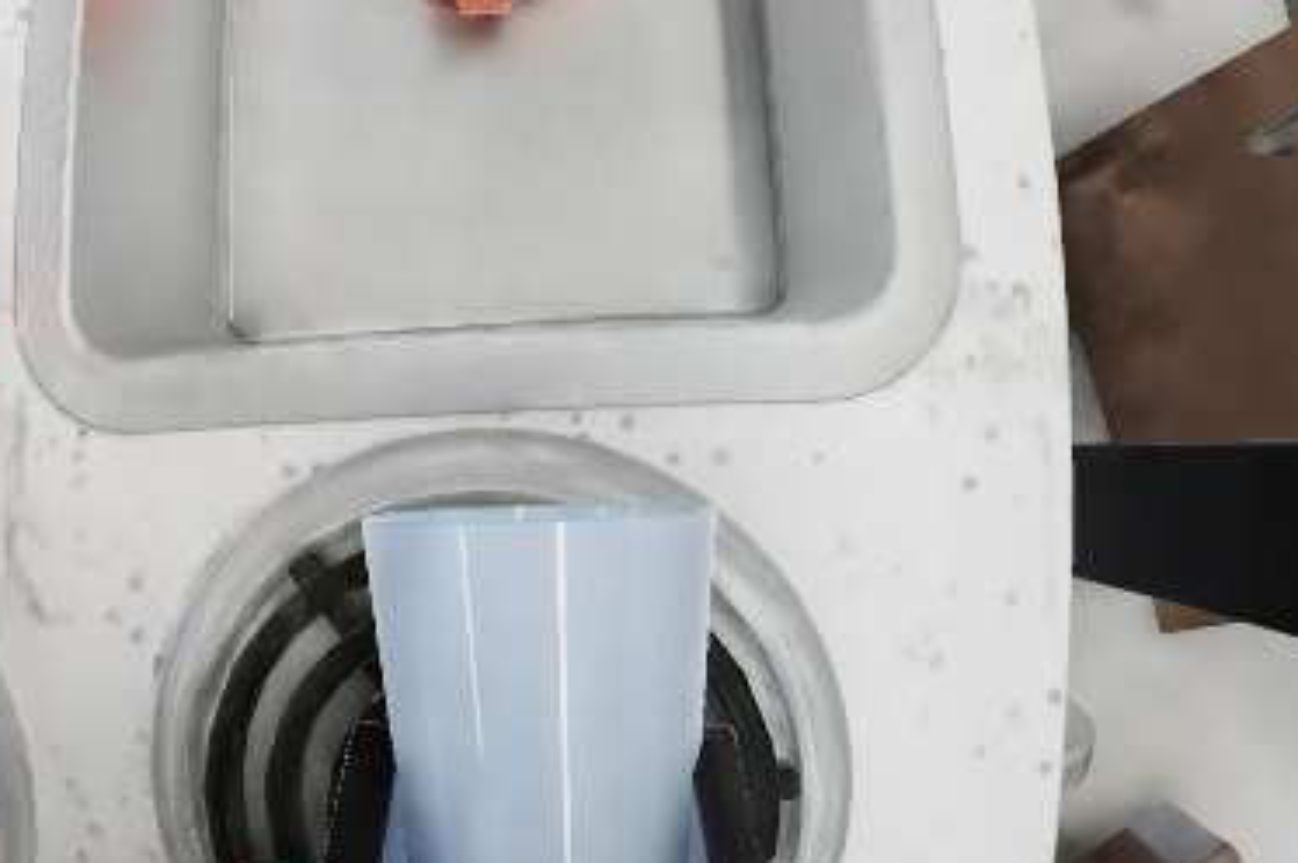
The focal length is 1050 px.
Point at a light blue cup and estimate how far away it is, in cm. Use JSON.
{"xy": [575, 850], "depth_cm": 12.0}
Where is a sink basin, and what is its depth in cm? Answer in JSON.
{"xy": [259, 220], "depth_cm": 25.1}
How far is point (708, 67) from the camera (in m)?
0.244
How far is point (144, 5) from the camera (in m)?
0.205
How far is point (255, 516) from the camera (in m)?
0.184
